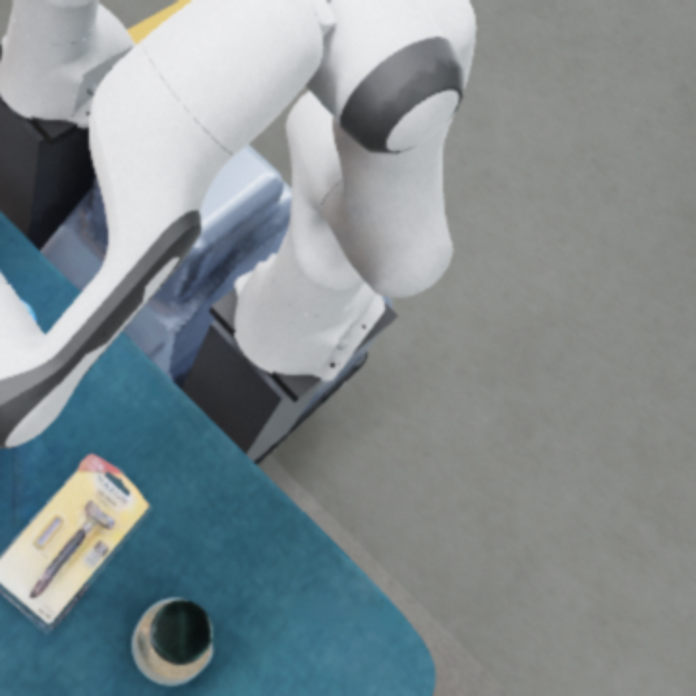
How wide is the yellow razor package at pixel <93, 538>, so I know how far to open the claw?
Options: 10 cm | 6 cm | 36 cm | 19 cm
10 cm
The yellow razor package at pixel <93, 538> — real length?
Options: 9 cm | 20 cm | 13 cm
20 cm
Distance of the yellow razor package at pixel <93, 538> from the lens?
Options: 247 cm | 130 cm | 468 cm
130 cm
